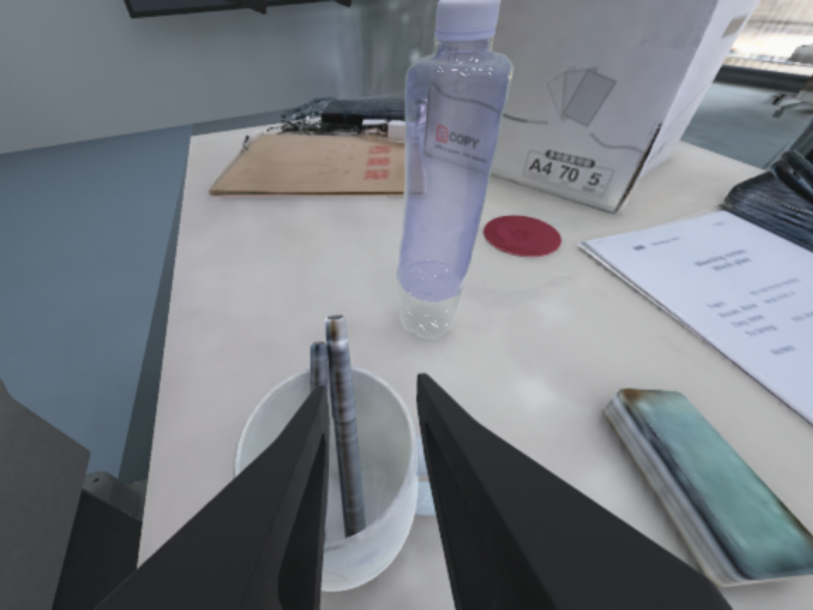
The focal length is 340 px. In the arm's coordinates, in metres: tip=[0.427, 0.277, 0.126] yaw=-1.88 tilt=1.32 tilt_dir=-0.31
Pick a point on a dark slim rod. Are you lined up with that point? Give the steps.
Dark slim rod: at (347, 444)
Where the gripper would land if lowered straight down: (379, 515)
Error right in the picture ~ -0.014 m
Error up in the picture ~ 0.017 m
Picture right, in the arm's axes = (cos(yaw), sin(yaw)) = (cos(-1.88), sin(-1.88)) = (-0.304, -0.953)
Picture up, in the arm's axes = (-sin(yaw), cos(yaw)) = (0.953, -0.304)
Move = error right * picture right + error up * picture up = -0.014 * (-0.304, -0.953) + 0.017 * (0.953, -0.304) = (0.020, 0.008) m
New position = tip + move = (0.427, 0.277) + (0.020, 0.008) = (0.447, 0.285) m
Length of the move = sqrt(0.020**2 + 0.008**2) = 0.022 m
Lined up (within 0.02 m)? 0.022 >= 0.02, so no
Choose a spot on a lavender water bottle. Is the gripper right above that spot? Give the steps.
Lavender water bottle: at (472, 79)
Where the gripper would land if lowered straight down: (379, 515)
Error right in the picture ~ 0.061 m
Error up in the picture ~ 0.140 m
Picture right, in the arm's axes = (cos(yaw), sin(yaw)) = (cos(-1.88), sin(-1.88)) = (-0.304, -0.953)
Picture up, in the arm's axes = (-sin(yaw), cos(yaw)) = (0.953, -0.304)
Move = error right * picture right + error up * picture up = 0.061 * (-0.304, -0.953) + 0.140 * (0.953, -0.304) = (0.115, -0.101) m
New position = tip + move = (0.427, 0.277) + (0.115, -0.101) = (0.542, 0.176) m
Length of the move = sqrt(0.115**2 + (-0.101)**2) = 0.153 m
Lined up (within 0.02 m)? 0.153 >= 0.02, so no
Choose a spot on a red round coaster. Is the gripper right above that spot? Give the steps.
Red round coaster: at (520, 242)
Where the gripper would land if lowered straight down: (379, 515)
Error right in the picture ~ 0.193 m
Error up in the picture ~ 0.282 m
Picture right, in the arm's axes = (cos(yaw), sin(yaw)) = (cos(-1.88), sin(-1.88)) = (-0.304, -0.953)
Picture up, in the arm's axes = (-sin(yaw), cos(yaw)) = (0.953, -0.304)
Move = error right * picture right + error up * picture up = 0.193 * (-0.304, -0.953) + 0.282 * (0.953, -0.304) = (0.210, -0.270) m
New position = tip + move = (0.427, 0.277) + (0.210, -0.270) = (0.637, 0.007) m
Length of the move = sqrt(0.210**2 + (-0.270)**2) = 0.342 m
Lined up (within 0.02 m)? 0.342 >= 0.02, so no
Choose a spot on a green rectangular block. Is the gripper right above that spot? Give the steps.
Green rectangular block: at (707, 510)
Where the gripper would land if lowered straight down: (379, 515)
Error right in the picture ~ 0.177 m
Error up in the picture ~ -0.013 m
Picture right, in the arm's axes = (cos(yaw), sin(yaw)) = (cos(-1.88), sin(-1.88)) = (-0.304, -0.953)
Picture up, in the arm's axes = (-sin(yaw), cos(yaw)) = (0.953, -0.304)
Move = error right * picture right + error up * picture up = 0.177 * (-0.304, -0.953) + (-0.013) * (0.953, -0.304) = (-0.066, -0.165) m
New position = tip + move = (0.427, 0.277) + (-0.066, -0.165) = (0.361, 0.112) m
Length of the move = sqrt((-0.066)**2 + (-0.165)**2) = 0.178 m
Lined up (within 0.02 m)? 0.178 >= 0.02, so no
